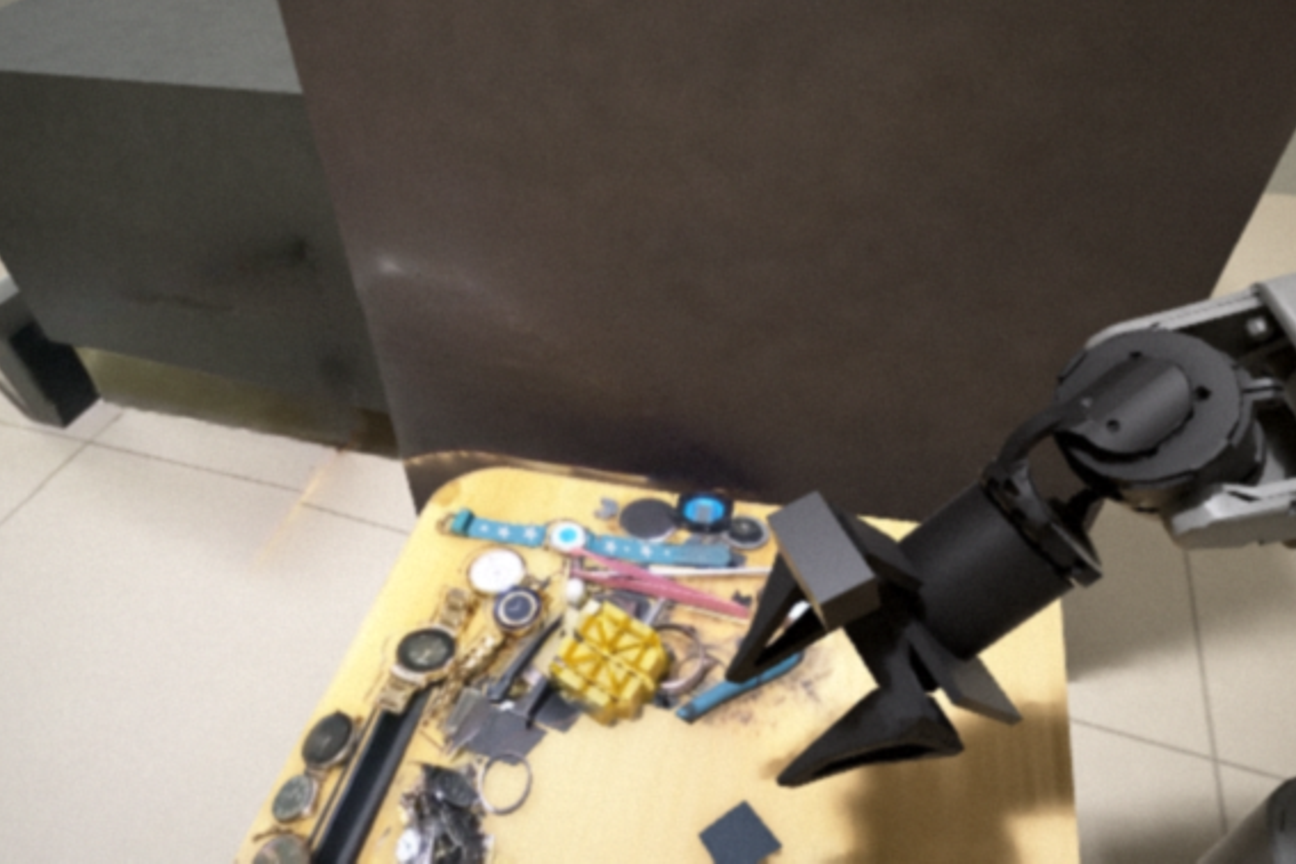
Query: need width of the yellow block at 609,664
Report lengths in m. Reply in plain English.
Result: Around 0.065 m, I'd say.
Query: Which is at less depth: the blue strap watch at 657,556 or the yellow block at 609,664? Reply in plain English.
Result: I'd say the yellow block.
